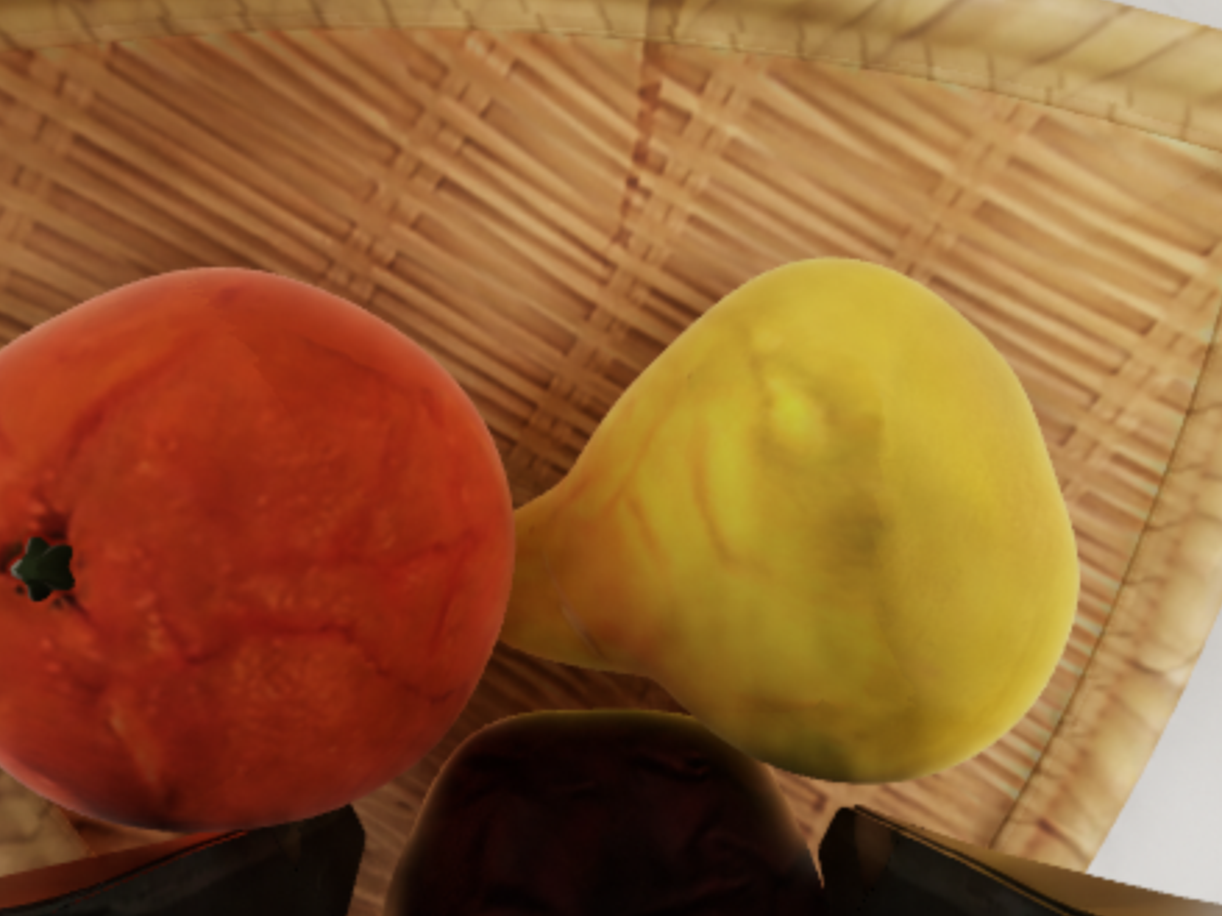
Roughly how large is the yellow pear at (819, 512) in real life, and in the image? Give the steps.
Physical size ≈ 5.8 cm
Opposite edges: (607, 414), (1071, 628)
Apparent size = √((1071 − 607)² + (628 − 414)²) = 511 px
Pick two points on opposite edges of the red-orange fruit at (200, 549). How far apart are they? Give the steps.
Physical size ≈ 5.7 cm
Opposite edges: (78, 305), (330, 809)
Apparent size = √((330 − 78)² + (809 − 305)²) = 563 px
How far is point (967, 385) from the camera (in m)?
0.096
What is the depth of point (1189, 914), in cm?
6.6
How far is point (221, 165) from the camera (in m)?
0.125
